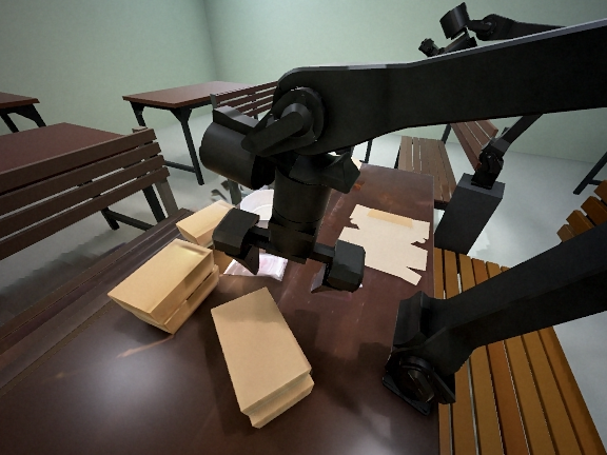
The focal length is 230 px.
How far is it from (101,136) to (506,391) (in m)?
1.797

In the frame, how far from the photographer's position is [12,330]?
0.677m

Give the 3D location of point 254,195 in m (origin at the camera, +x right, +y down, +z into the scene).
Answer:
(-0.133, -0.090, 0.654)

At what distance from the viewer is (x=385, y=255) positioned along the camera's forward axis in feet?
1.787

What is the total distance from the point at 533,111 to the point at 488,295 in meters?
0.159

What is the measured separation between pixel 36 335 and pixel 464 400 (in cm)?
113.0

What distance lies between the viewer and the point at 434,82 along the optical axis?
0.129 meters

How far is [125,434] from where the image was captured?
29.7 cm

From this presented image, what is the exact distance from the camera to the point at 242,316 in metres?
0.316

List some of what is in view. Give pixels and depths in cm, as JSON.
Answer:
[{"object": "flattened beige cardboard box", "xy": [380, 226], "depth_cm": 62.9}, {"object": "brown box", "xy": [261, 353], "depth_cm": 27.9}]

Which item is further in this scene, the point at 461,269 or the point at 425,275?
the point at 461,269

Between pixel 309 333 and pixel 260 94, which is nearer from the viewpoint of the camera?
pixel 309 333

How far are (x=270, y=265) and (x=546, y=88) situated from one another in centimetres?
45.8

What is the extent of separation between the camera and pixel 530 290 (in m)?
0.176

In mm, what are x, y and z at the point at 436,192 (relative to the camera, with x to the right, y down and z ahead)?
(770, -205, 1330)

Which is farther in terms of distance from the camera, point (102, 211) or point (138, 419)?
point (102, 211)

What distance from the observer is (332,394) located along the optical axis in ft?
1.085

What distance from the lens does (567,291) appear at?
0.160 m
